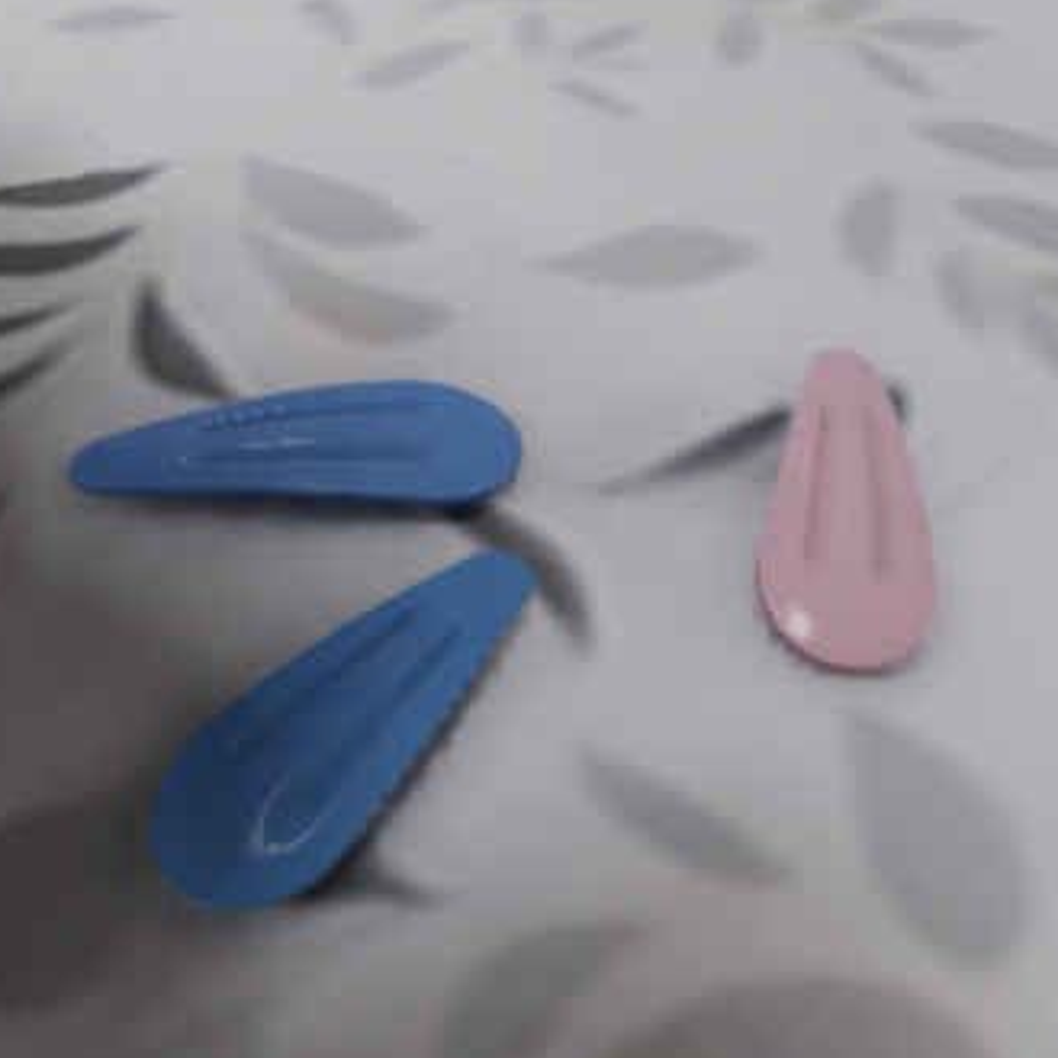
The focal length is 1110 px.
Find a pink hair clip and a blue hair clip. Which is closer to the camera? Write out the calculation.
Pink hair clip: at (840, 438), depth ≈ 11.1 cm
Blue hair clip: at (278, 789), depth ≈ 8.8 cm
Comparison: 8.8 < 11.1
Closer: blue hair clip
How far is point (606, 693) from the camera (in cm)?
9.9
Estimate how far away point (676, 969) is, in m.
0.084
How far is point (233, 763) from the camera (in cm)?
9.0
